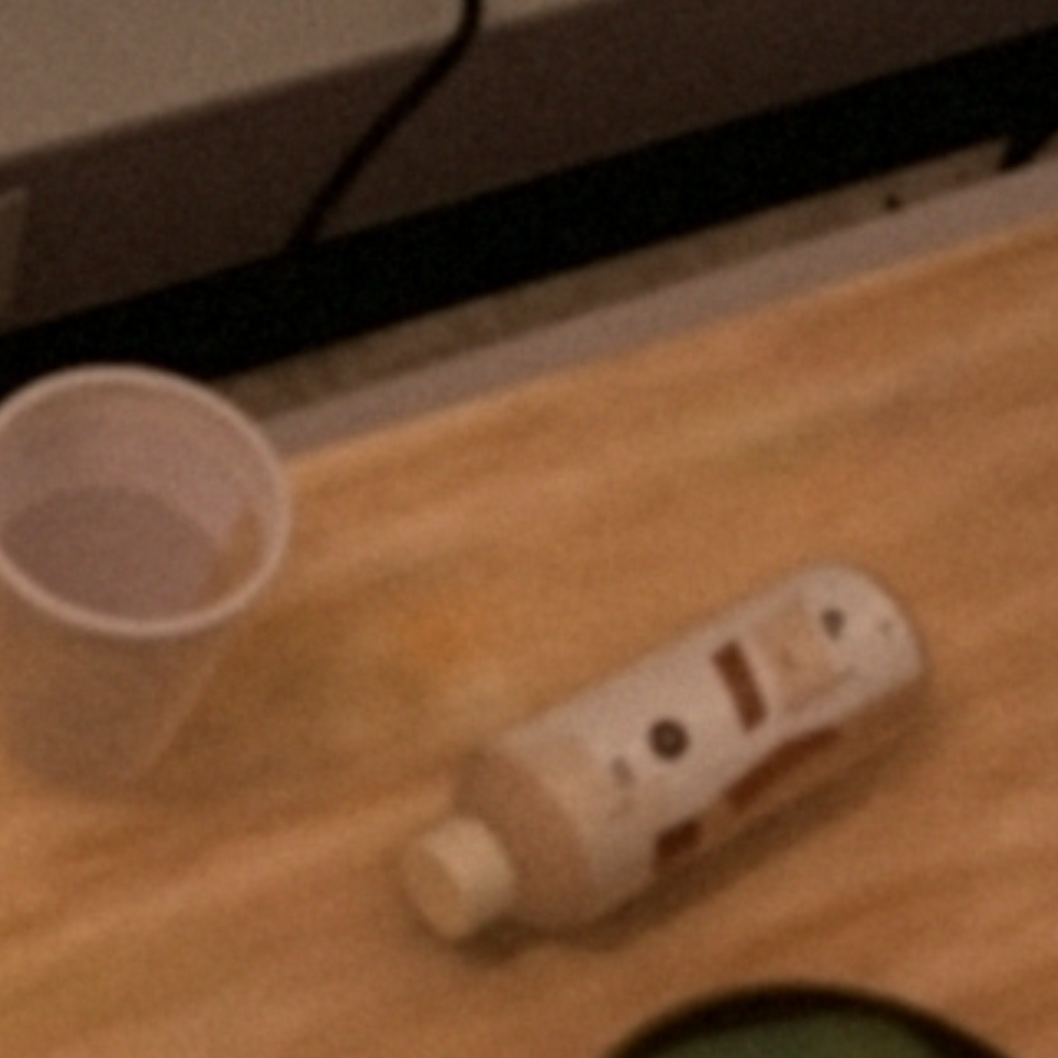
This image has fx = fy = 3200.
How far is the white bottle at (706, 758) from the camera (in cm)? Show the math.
Real span ≈ 6.7 cm
Edge pixels: (649, 655), (744, 826)
Span in pixels = sqrt((744 - 649)^2 + (826 - 655)^2) = 196 px
Distance = focal length * real span / span in pixels = 3200 * 6.7 / 196 = 109.4 cm
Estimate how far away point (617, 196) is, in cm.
182.7
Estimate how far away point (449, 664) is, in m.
1.151
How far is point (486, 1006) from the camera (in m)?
1.077
